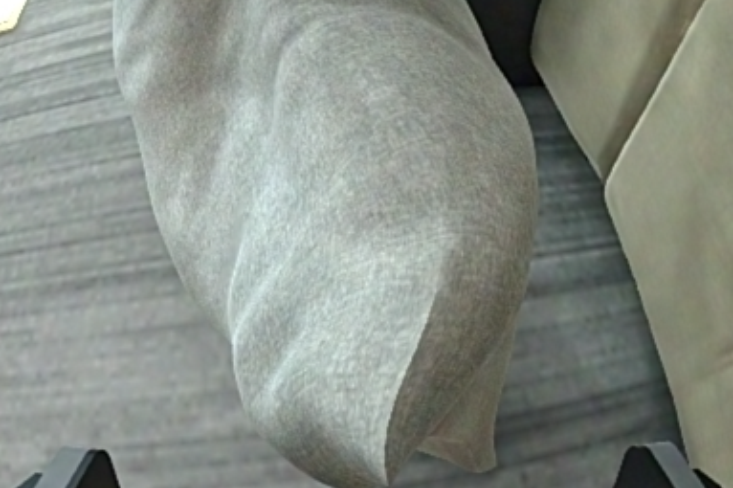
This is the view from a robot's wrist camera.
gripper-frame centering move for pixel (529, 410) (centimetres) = right by 15 and down by 22
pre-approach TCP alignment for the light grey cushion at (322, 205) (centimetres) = left by 1 and up by 3
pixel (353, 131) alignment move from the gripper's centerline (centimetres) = left by 0 and up by 5
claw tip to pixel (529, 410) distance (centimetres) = 41
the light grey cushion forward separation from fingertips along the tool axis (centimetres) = 5
